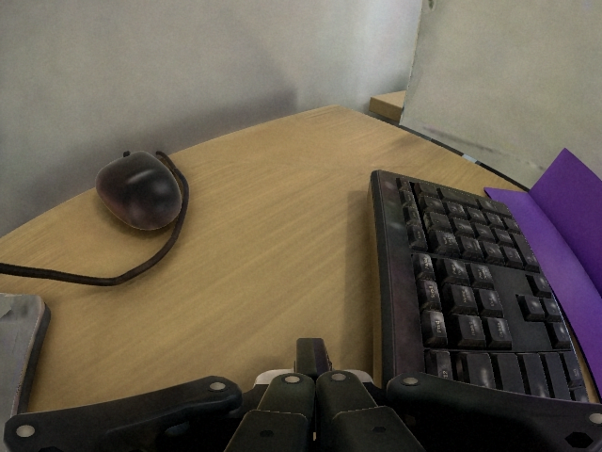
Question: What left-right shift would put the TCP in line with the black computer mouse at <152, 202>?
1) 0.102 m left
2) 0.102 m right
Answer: 1

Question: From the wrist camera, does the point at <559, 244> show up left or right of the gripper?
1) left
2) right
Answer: 2

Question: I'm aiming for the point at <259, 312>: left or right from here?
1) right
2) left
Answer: 2

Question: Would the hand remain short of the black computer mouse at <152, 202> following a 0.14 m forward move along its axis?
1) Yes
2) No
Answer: 2

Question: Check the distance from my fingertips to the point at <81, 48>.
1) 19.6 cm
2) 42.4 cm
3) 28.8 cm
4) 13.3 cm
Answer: 3

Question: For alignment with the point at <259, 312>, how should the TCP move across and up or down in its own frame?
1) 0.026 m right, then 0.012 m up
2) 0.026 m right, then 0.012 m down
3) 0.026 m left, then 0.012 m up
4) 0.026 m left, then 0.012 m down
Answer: 3

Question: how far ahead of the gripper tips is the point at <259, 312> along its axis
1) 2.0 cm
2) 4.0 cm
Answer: 2

